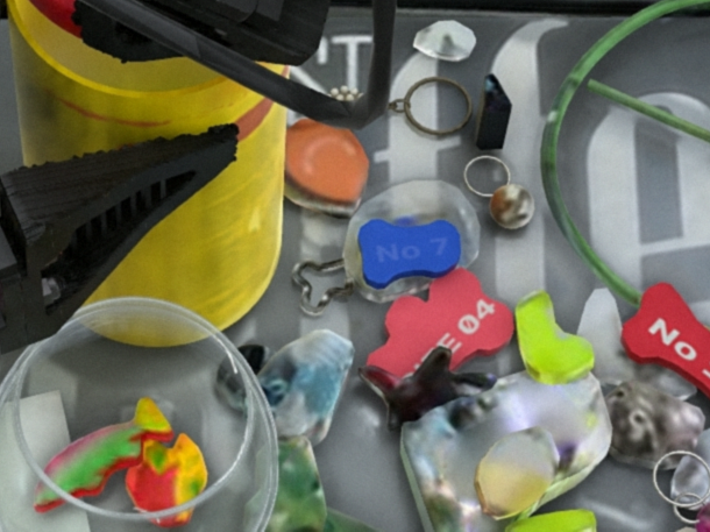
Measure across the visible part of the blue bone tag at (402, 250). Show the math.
True span ~ 3.3 cm
Edges: (360, 256), (459, 242)
Span in pixels = sqrt((459 - 360)**2 + (256 - 242)**2) = 100 px
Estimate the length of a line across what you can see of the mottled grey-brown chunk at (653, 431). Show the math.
True span ~ 2.9 cm
Edges: (607, 412), (694, 449)
Span in pixels = sqrt((694 - 607)**2 + (449 - 412)**2) = 95 px
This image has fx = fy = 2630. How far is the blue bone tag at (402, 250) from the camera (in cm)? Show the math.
Distance from the camera = focal length * true span / span in pixels = 2630 * 3.3 / 100 = 86.8 cm
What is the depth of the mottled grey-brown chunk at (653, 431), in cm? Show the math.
Distance from the camera = focal length * true span / span in pixels = 2630 * 2.9 / 95 = 80.3 cm
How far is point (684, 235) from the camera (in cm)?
88.1
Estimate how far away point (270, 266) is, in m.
0.86
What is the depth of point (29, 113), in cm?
77.2
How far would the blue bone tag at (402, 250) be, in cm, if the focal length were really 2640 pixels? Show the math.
Distance from the camera = focal length * true span / span in pixels = 2640 * 3.3 / 100 = 87.1 cm
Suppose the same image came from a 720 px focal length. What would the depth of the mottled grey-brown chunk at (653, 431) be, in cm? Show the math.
Distance from the camera = focal length * true span / span in pixels = 720 * 2.9 / 95 = 22.0 cm
